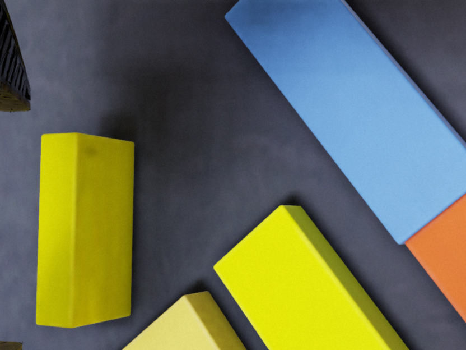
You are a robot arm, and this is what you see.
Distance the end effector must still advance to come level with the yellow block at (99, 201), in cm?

1.6 centimetres.

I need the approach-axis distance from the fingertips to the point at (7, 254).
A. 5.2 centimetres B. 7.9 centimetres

A.

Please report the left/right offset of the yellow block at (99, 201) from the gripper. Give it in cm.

Right 1.7 centimetres.

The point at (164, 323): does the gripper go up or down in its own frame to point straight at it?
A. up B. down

B.

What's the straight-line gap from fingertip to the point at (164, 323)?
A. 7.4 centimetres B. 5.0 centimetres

B.

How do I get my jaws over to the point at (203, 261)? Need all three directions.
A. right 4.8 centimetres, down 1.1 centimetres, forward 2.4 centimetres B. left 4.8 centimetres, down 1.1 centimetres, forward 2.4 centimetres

A.

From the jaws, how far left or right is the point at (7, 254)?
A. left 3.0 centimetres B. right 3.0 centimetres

A.

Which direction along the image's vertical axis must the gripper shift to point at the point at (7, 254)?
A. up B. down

B.

